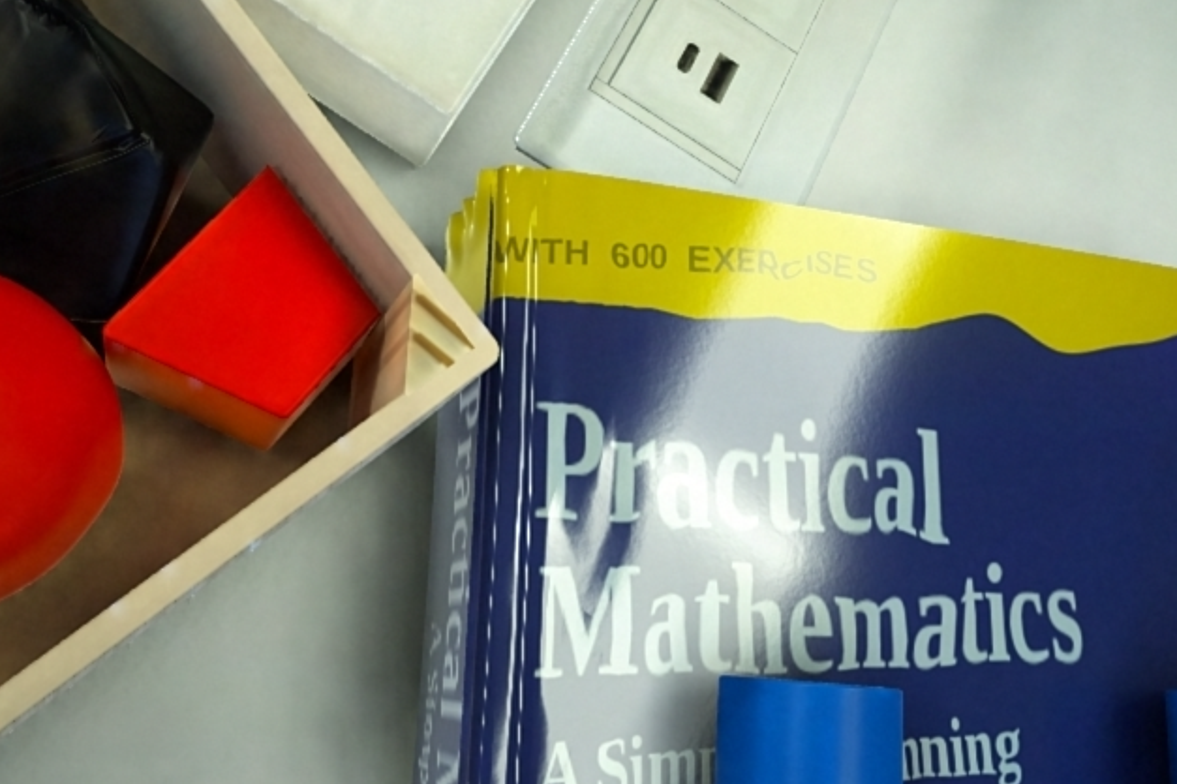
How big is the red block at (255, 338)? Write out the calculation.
Physical size ≈ 3.3 cm
Edges: (174, 258), (315, 398)
Apparent size = √((315 − 174)² + (398 − 258)²) = 199 px
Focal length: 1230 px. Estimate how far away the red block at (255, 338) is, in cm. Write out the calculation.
Distance = focal length × physical size ÷ apparent size = 1230 × 3.3 ÷ 199 = 20.4 cm
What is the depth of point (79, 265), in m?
0.209
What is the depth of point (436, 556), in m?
0.238
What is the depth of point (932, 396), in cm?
24.1
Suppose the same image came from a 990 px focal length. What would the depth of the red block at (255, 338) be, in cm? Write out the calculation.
Distance = focal length × physical size ÷ apparent size = 990 × 3.3 ÷ 199 = 16.4 cm
